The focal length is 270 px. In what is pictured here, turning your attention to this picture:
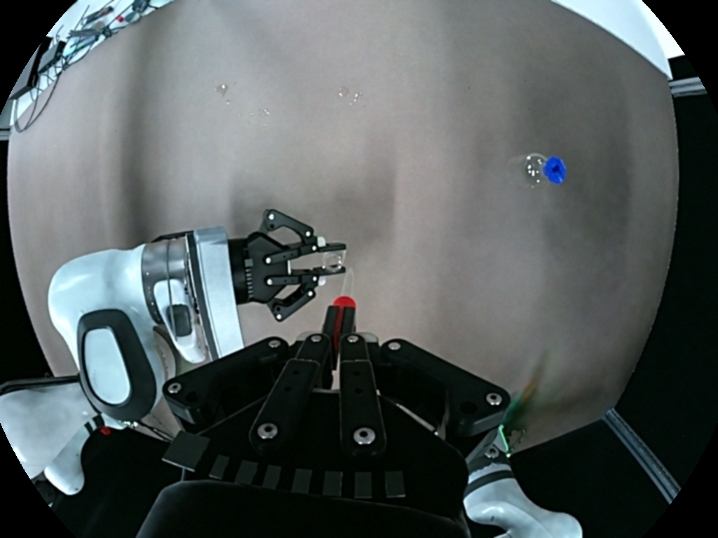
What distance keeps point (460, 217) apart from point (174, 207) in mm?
495

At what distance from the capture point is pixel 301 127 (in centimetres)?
36.6

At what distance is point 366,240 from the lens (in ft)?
1.36

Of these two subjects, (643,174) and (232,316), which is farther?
(643,174)

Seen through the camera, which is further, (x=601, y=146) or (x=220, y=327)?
(x=601, y=146)

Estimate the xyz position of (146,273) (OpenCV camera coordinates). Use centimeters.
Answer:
(-19.6, 0.4, 19.5)

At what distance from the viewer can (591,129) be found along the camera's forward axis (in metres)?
0.34

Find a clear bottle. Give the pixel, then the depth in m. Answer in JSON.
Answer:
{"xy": [536, 167], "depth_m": 0.304}

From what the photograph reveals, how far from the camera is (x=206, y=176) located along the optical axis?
38.6 centimetres

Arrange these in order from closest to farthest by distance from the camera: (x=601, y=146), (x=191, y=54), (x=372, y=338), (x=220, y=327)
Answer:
(x=372, y=338) < (x=220, y=327) < (x=191, y=54) < (x=601, y=146)

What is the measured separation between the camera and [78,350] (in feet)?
0.47

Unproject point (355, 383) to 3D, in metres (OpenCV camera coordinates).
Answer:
(-0.001, 0.037, 0.081)

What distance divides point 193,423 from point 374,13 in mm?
537

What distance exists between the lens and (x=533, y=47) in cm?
30.2

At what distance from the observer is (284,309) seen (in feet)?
1.01

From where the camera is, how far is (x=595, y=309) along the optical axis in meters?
0.45

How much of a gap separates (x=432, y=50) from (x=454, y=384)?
18.42 inches

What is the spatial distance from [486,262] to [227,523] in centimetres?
46.6
